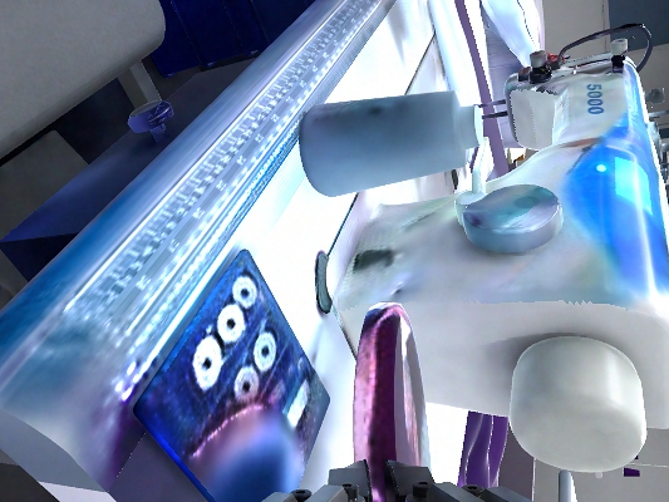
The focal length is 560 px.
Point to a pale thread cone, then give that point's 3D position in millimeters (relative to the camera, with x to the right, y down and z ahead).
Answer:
(340, 136), at (4, -72, 352)

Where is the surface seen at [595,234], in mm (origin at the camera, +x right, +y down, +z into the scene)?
(162, -11, 348)

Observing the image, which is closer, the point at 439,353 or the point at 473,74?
the point at 439,353

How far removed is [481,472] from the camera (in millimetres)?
860

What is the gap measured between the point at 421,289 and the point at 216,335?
15.3 centimetres

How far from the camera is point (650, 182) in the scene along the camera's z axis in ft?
1.335

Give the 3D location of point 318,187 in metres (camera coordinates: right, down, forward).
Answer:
(-0.011, -0.042, 0.373)

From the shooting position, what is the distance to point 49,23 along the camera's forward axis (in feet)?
2.428

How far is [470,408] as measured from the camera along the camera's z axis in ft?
1.364

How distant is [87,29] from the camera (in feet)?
2.605

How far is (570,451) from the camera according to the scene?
319 mm

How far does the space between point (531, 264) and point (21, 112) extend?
25.31 inches

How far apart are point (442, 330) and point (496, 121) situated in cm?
77.7

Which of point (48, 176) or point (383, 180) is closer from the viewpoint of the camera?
point (383, 180)

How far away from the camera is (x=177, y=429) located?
0.243 m

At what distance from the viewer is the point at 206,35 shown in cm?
118.1

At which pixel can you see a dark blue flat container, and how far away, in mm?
[250, 428], 290 mm

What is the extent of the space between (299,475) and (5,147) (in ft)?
1.873
